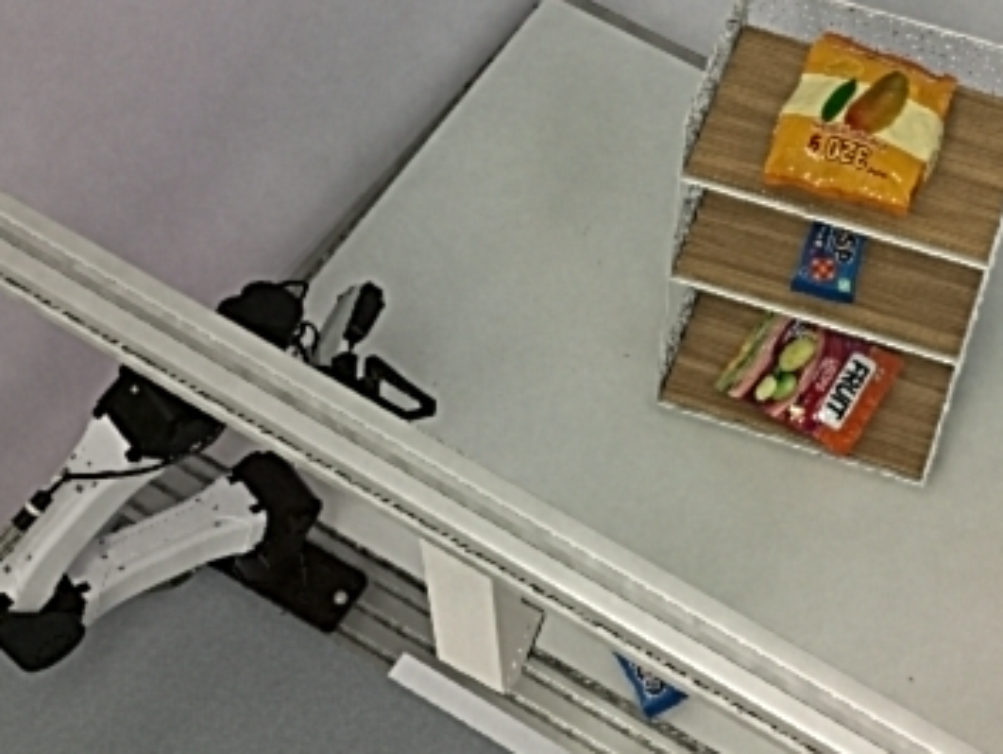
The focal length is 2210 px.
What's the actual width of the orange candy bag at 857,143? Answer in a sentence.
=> The estimated width of the orange candy bag at 857,143 is 0.5 ft.
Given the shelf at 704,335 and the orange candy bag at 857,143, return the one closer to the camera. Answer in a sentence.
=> Of the two, the shelf at 704,335 and the orange candy bag at 857,143, the one nearest the camera is the orange candy bag.
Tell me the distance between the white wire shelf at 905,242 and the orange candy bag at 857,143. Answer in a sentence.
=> The white wire shelf at 905,242 and the orange candy bag at 857,143 are 0.3 ft apart.
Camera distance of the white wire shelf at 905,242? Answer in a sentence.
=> The distance from the camera to the white wire shelf at 905,242 comes out to 6.6 ft.
